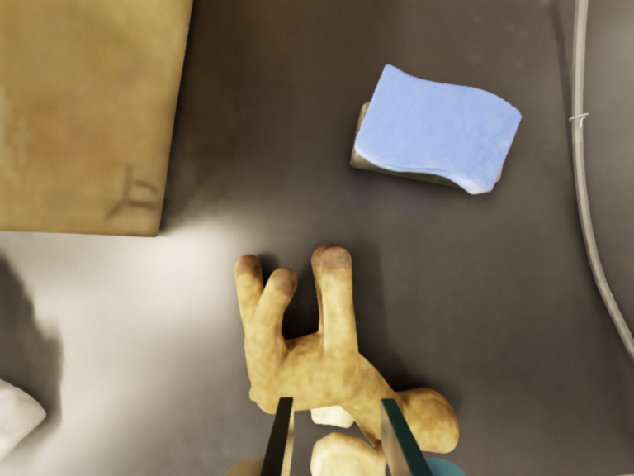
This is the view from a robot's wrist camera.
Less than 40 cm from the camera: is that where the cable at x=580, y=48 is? Yes.
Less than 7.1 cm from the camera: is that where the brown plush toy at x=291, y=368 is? No.
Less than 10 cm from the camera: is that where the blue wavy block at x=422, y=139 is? No.
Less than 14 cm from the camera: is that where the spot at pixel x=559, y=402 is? No.
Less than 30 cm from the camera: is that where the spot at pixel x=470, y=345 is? Yes.
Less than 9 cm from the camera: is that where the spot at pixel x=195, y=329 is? No.
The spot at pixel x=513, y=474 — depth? 20 cm.
